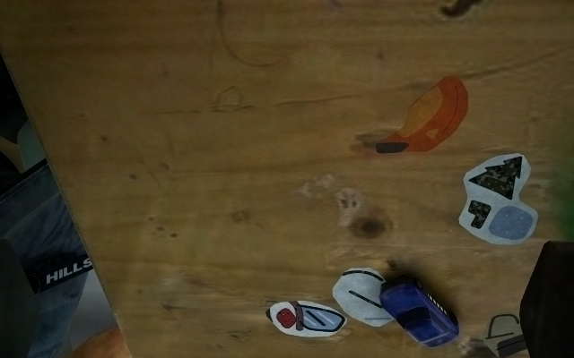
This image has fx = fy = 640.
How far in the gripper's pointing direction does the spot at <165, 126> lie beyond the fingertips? 22.3 cm
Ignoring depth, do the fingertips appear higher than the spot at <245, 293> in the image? yes
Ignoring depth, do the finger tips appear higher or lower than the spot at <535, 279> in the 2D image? higher
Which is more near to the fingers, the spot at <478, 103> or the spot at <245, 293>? the spot at <478, 103>
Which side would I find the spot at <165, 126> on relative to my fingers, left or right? left
